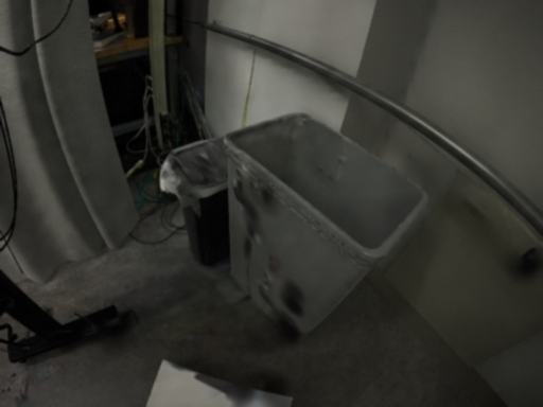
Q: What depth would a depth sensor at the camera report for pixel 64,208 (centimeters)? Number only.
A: 86
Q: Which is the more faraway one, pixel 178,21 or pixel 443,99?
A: pixel 178,21
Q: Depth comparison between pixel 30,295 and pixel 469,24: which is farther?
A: pixel 30,295
